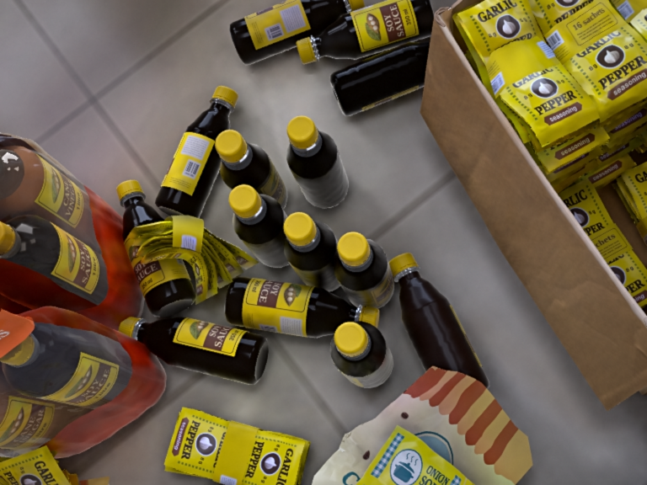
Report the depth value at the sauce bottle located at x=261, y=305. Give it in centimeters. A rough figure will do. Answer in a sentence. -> From where the picture was taken, the sauce bottle located at x=261, y=305 is about 87 cm away.
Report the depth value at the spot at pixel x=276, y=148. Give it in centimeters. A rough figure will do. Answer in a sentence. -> From where the picture was taken, the spot at pixel x=276, y=148 is about 99 cm away.
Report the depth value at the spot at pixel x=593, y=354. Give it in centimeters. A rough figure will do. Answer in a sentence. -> From where the picture was taken, the spot at pixel x=593, y=354 is about 73 cm away.
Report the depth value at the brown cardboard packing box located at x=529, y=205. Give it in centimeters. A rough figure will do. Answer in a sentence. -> From where the picture was taken, the brown cardboard packing box located at x=529, y=205 is about 72 cm away.
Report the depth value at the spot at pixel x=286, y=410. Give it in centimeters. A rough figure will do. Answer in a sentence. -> From where the picture was taken, the spot at pixel x=286, y=410 is about 89 cm away.
